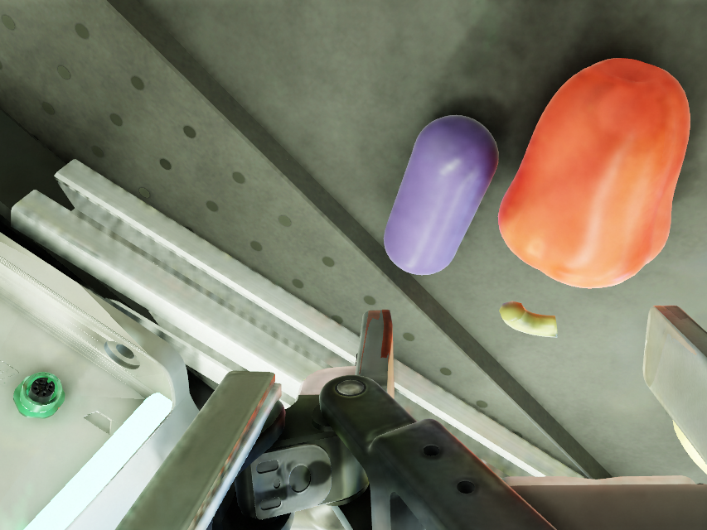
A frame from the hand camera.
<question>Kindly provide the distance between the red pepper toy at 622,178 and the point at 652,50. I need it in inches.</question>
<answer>approx. 1.7 in</answer>
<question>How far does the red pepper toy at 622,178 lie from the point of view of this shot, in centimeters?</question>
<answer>approx. 16.3 cm</answer>
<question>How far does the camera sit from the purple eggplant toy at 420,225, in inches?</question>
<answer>approx. 8.5 in</answer>
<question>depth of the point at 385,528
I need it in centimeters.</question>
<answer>approx. 9.8 cm</answer>
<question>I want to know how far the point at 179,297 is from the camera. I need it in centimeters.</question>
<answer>approx. 26.7 cm</answer>
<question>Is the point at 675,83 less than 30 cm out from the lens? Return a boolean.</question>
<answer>true</answer>
